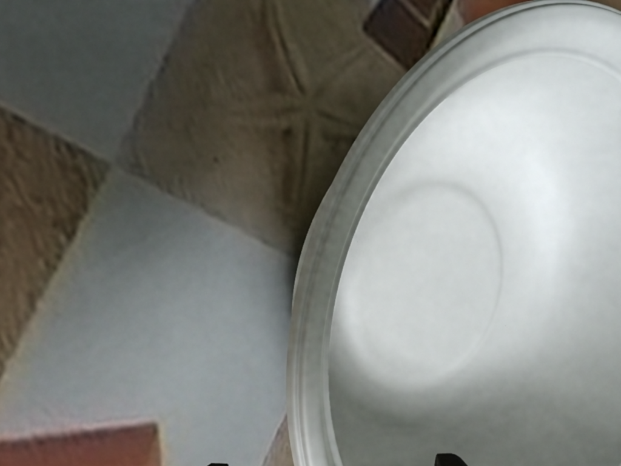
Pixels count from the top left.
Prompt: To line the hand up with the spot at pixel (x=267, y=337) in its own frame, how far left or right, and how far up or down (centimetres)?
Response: left by 1.5 and down by 1.6

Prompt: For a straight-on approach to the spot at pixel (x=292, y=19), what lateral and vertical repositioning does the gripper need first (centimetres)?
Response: left by 0.9 and up by 5.3

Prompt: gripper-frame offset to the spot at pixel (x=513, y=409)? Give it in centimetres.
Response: right by 5.3, down by 5.6 and forward by 9.0

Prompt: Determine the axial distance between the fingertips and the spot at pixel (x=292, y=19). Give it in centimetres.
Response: 8.8

